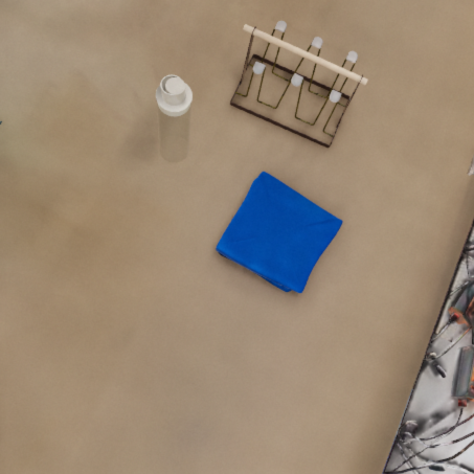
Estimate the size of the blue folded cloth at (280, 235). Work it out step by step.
Real size ≈ 18.1 cm
Edge pixels: (237, 210), (319, 257)
Size in pixels = √((319 − 237)² + (257 − 210)²) = 95 px
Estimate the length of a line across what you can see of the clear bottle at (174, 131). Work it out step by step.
Real size ≈ 5.7 cm
Edge pixels: (158, 131), (190, 131)
Size in pixels = 190 − 158 = 32 px
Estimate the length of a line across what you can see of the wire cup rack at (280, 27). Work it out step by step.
Real size ≈ 17.6 cm
Edge pixels: (274, 124), (308, 46)
Size in pixels = √((308 − 274)² + (124 − 46)²) = 85 px
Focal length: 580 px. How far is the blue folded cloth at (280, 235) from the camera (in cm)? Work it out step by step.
Distance = focal length × real size / size in pixels = 580 × 18.1 / 95 = 110.5 cm
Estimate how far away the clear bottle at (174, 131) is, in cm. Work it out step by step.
Distance = focal length × real size / size in pixels = 580 × 5.7 / 32 = 103.3 cm
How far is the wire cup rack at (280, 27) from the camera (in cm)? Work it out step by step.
Distance = focal length × real size / size in pixels = 580 × 17.6 / 85 = 120.1 cm
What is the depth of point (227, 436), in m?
1.016
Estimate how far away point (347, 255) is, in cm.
115.1
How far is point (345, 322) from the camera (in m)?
1.110
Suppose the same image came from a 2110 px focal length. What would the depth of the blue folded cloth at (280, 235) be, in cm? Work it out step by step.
Distance = focal length × real size / size in pixels = 2110 × 18.1 / 95 = 402.0 cm
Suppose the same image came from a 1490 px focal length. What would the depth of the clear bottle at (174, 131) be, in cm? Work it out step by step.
Distance = focal length × real size / size in pixels = 1490 × 5.7 / 32 = 265.4 cm
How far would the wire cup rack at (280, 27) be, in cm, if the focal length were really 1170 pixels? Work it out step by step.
Distance = focal length × real size / size in pixels = 1170 × 17.6 / 85 = 242.3 cm
